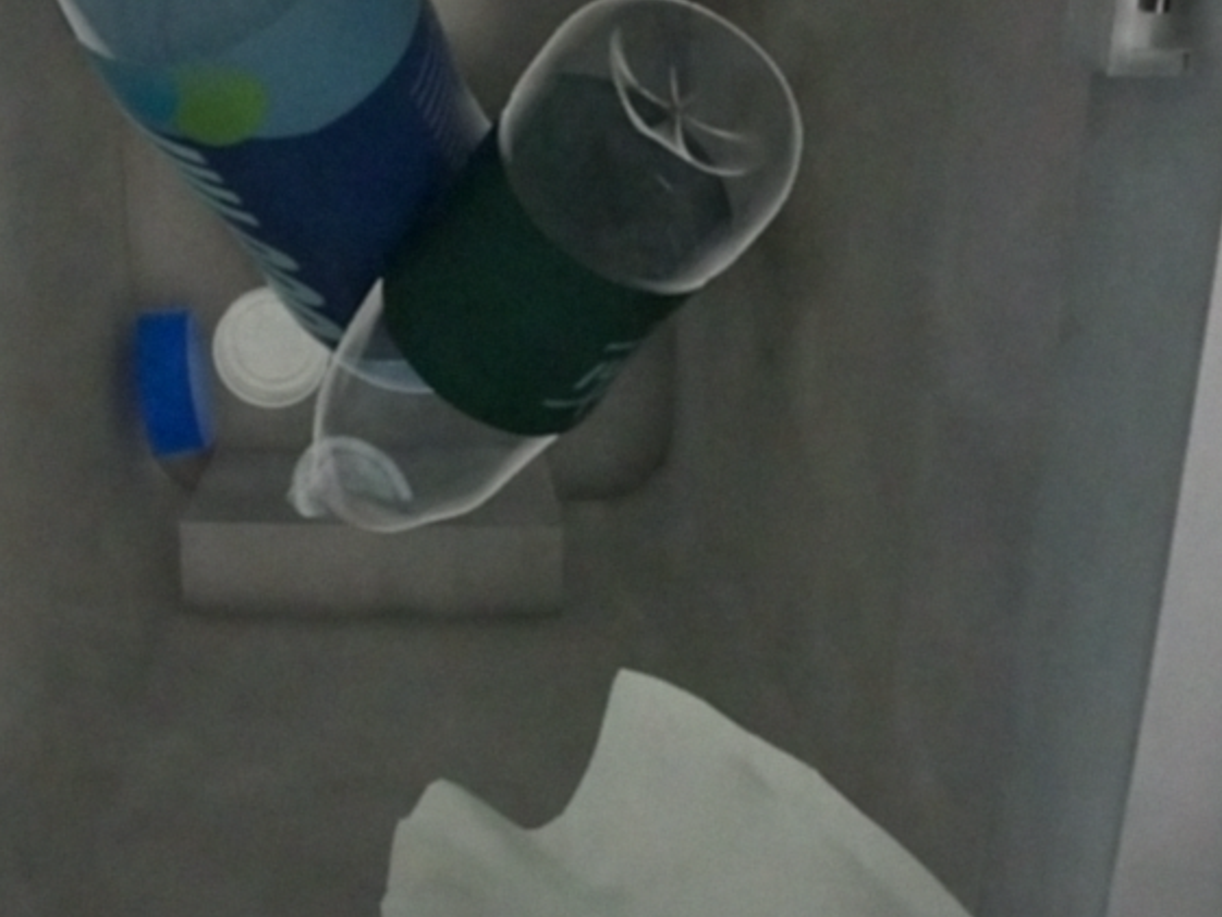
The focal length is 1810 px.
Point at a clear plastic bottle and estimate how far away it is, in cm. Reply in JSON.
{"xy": [656, 147], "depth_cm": 32.5}
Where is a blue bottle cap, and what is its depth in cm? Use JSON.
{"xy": [177, 347], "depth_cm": 48.0}
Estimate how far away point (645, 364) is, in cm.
52.1
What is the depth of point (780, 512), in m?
0.382
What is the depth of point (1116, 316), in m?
0.191
